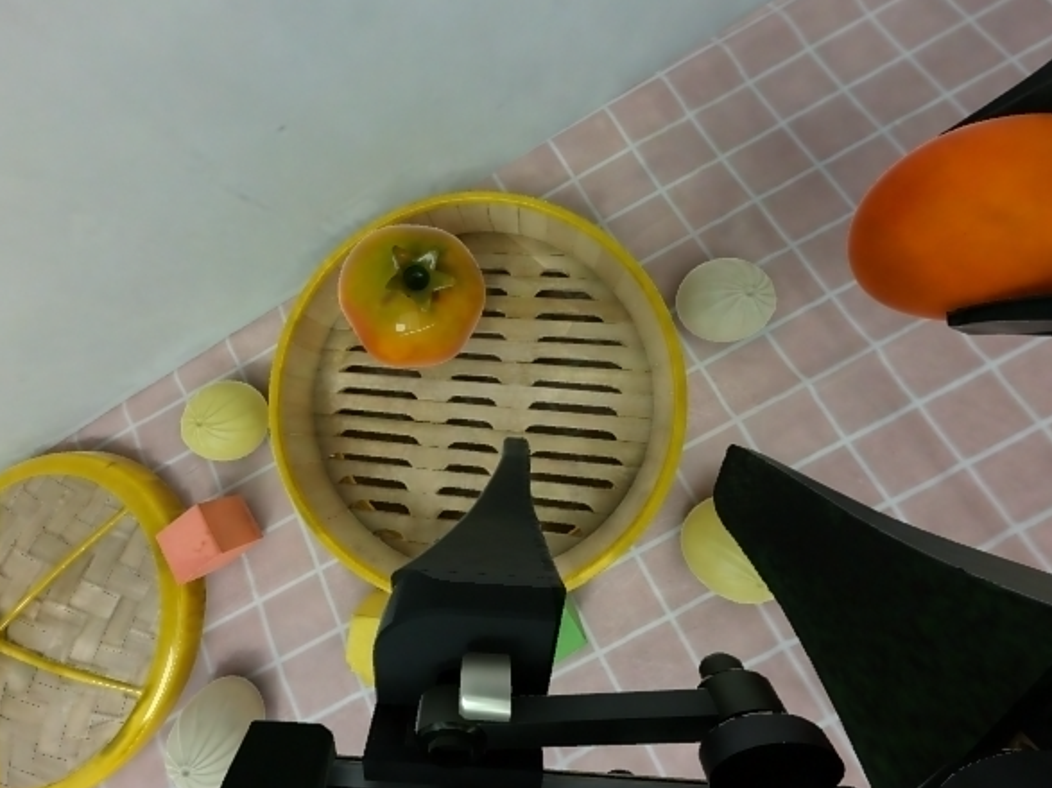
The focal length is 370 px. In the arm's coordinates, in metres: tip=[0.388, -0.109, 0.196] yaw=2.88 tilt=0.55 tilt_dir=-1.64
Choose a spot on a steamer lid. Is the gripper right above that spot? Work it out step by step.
Steamer lid: at (31, 609)
Going straight down, the gripper lands at: (578, 449)
Offset right in the image ≈ -0.334 m
Offset up in the image ≈ -0.120 m
Image right, in the arm's axes = (cos(yaw), sin(yaw)) = (cos(2.88), sin(2.88)) = (-0.966, 0.259)
Image up, in the arm's axes = (-sin(yaw), cos(yaw)) = (-0.259, -0.966)
Move = offset right * image right + offset up * image up = -0.334 * (-0.966, 0.259) + (-0.120) * (-0.259, -0.966) = (0.354, 0.029) m
Target = tip + move = (0.388, -0.109) + (0.354, 0.029) = (0.742, -0.080) m
Distance to move = sqrt(0.354^2 + 0.029^2) = 0.355 m
Lined up (within 0.02 m)? 0.355 >= 0.02, so no
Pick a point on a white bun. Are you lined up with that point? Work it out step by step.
White bun: at (719, 316)
Going straight down, the gripper lands at: (578, 449)
Offset right in the image ≈ 0.076 m
Offset up in the image ≈ 0.079 m
Image right, in the arm's axes = (cos(yaw), sin(yaw)) = (cos(2.88), sin(2.88)) = (-0.966, 0.259)
Image up, in the arm's axes = (-sin(yaw), cos(yaw)) = (-0.259, -0.966)
Move = offset right * image right + offset up * image up = 0.076 * (-0.966, 0.259) + 0.079 * (-0.259, -0.966) = (-0.094, -0.057) m
Target = tip + move = (0.388, -0.109) + (-0.094, -0.057) = (0.294, -0.166) m
Distance to move = sqrt((-0.094)^2 + (-0.057)^2) = 0.110 m
Lined up (within 0.02 m)? 0.110 >= 0.02, so no
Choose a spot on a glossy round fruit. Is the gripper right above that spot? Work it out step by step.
Glossy round fruit: at (398, 323)
Going straight down, the gripper lands at: (578, 449)
Offset right in the image ≈ -0.089 m
Offset up in the image ≈ 0.053 m
Image right, in the arm's axes = (cos(yaw), sin(yaw)) = (cos(2.88), sin(2.88)) = (-0.966, 0.259)
Image up, in the arm's axes = (-sin(yaw), cos(yaw)) = (-0.259, -0.966)
Move = offset right * image right + offset up * image up = -0.089 * (-0.966, 0.259) + 0.053 * (-0.259, -0.966) = (0.072, -0.074) m
Target = tip + move = (0.388, -0.109) + (0.072, -0.074) = (0.460, -0.183) m
Distance to move = sqrt(0.072^2 + (-0.074)^2) = 0.103 m
Lined up (within 0.02 m)? 0.103 >= 0.02, so no
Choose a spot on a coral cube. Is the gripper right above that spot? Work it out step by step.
Coral cube: at (189, 543)
Going straight down, the gripper lands at: (578, 449)
Offset right in the image ≈ -0.233 m
Offset up in the image ≈ -0.071 m
Image right, in the arm's axes = (cos(yaw), sin(yaw)) = (cos(2.88), sin(2.88)) = (-0.966, 0.259)
Image up, in the arm's axes = (-sin(yaw), cos(yaw)) = (-0.259, -0.966)
Move = offset right * image right + offset up * image up = -0.233 * (-0.966, 0.259) + (-0.071) * (-0.259, -0.966) = (0.243, 0.008) m
Target = tip + move = (0.388, -0.109) + (0.243, 0.008) = (0.631, -0.101) m
Distance to move = sqrt(0.243^2 + 0.008^2) = 0.243 m
Lined up (within 0.02 m)? 0.243 >= 0.02, so no
